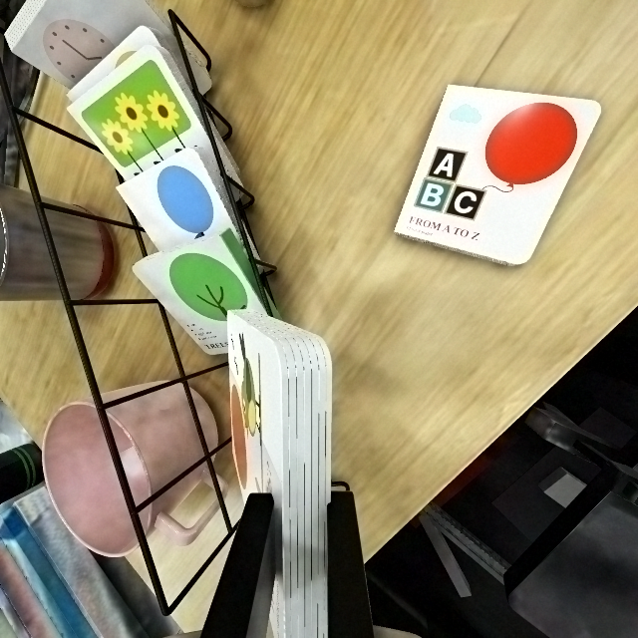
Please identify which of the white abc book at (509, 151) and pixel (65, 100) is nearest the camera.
the white abc book at (509, 151)
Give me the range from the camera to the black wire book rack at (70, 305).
roughly 0.154 meters
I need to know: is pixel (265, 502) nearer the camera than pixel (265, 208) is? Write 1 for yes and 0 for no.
1
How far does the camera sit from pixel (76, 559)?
roughly 0.339 meters
